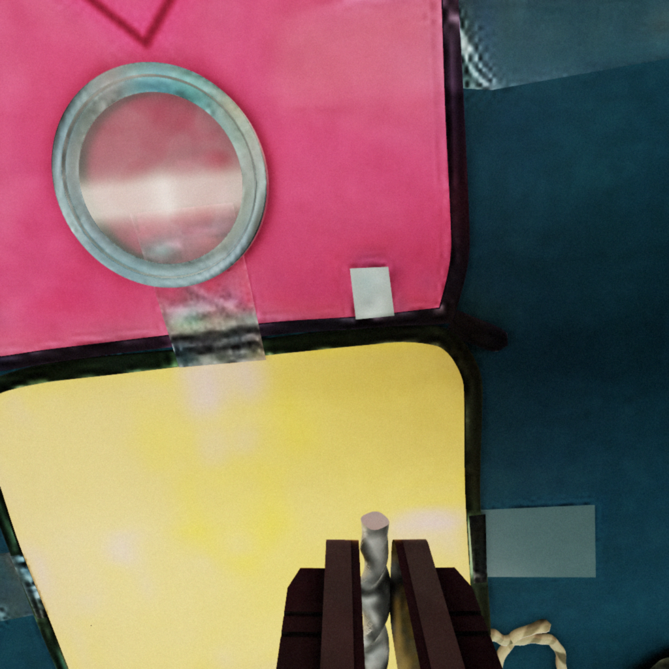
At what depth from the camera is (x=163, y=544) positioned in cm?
30.1

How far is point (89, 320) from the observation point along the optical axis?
26.0 cm

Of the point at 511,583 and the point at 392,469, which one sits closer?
the point at 392,469

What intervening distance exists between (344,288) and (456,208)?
70 millimetres

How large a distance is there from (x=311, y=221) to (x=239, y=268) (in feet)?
0.150

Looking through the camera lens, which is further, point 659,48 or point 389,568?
point 389,568

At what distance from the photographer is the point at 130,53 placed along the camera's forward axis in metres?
0.223

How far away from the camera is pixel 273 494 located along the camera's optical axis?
0.290m

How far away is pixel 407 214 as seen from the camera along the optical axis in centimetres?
24.3

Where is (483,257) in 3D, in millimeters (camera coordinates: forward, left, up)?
(252, -79, 41)

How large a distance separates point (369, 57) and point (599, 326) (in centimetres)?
18.5

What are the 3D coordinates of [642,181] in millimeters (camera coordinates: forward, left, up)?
(240, -156, 77)

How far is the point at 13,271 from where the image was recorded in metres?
0.253

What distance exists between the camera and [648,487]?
290mm

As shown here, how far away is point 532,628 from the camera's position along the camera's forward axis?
0.317 meters

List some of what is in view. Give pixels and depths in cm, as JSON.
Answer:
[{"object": "rope", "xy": [519, 634], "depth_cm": 31.8}]

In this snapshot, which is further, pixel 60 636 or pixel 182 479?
pixel 60 636

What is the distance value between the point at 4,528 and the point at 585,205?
1.277 feet
